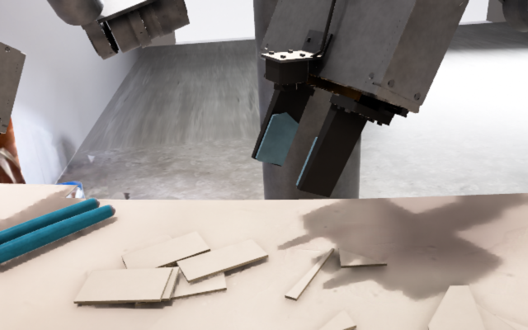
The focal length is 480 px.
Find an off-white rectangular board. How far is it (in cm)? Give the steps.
Pixel: (239, 251)
Edge pixels: (182, 272), (260, 247)
Size in pixels = √((260 - 182)² + (272 - 247)²) = 82 px
Real size ≈ 7.2 cm
Depth = focal length × real size / size in pixels = 480 × 7.2 / 82 = 42.1 cm
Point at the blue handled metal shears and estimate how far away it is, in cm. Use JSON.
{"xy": [10, 245], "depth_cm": 43.8}
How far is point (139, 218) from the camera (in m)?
0.508
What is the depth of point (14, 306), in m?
0.389
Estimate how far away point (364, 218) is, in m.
0.466
